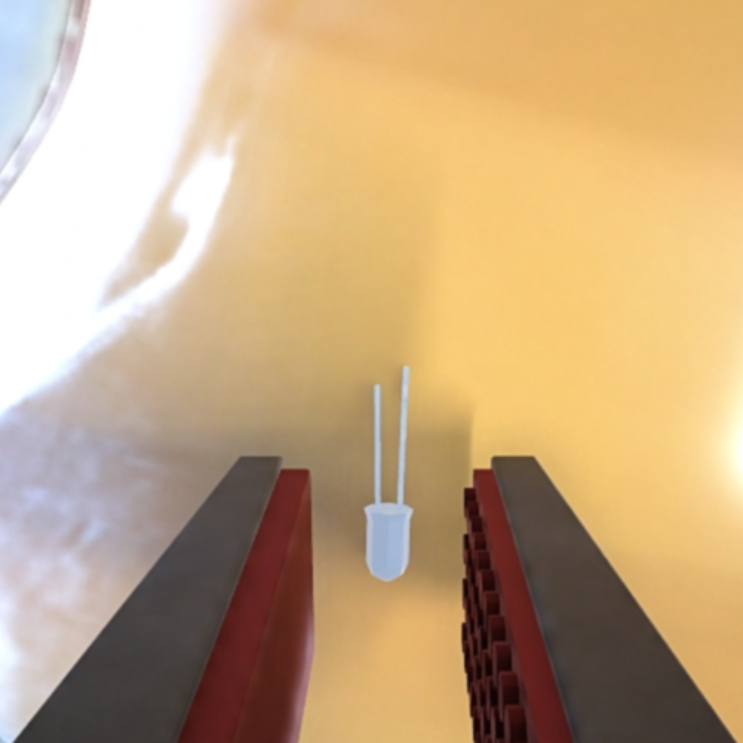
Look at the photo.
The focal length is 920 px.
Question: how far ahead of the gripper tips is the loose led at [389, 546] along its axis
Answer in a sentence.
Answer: Only counting the approach direction, the loose led at [389, 546] is forward of the fingertip plane by 0.9 cm.

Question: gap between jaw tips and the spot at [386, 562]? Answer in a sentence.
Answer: The spot at [386, 562] is located 0.9 cm from the end effector's fingertips.

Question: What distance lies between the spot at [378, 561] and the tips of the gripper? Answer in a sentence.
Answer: Measured from the fingertips, the spot at [378, 561] is 1.0 cm away.

